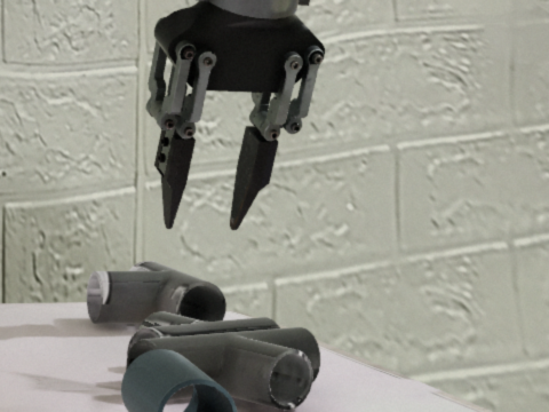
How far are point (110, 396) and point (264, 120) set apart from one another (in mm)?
230

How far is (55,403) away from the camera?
1.38 meters

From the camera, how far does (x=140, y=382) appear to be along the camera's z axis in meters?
1.29

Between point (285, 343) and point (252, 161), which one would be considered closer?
point (285, 343)

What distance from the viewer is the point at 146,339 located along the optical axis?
139.0 cm

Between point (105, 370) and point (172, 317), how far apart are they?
46 mm

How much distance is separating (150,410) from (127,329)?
36.6 cm

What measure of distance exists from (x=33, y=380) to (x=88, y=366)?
0.06 metres

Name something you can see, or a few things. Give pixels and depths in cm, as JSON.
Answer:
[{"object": "teal pipe sleeve", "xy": [169, 372], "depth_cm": 127.4}]

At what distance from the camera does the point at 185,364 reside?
1289 millimetres

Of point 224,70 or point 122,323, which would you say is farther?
point 122,323

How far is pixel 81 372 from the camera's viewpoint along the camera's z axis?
1472 millimetres

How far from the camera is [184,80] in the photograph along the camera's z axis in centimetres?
152.1

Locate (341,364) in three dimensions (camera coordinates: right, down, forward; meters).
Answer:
(0.036, 0.086, 1.538)

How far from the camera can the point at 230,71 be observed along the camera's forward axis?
153.7 centimetres

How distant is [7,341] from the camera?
5.116ft

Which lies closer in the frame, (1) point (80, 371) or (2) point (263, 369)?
(2) point (263, 369)

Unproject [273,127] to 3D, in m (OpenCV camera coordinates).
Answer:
(0.000, -0.043, 1.566)
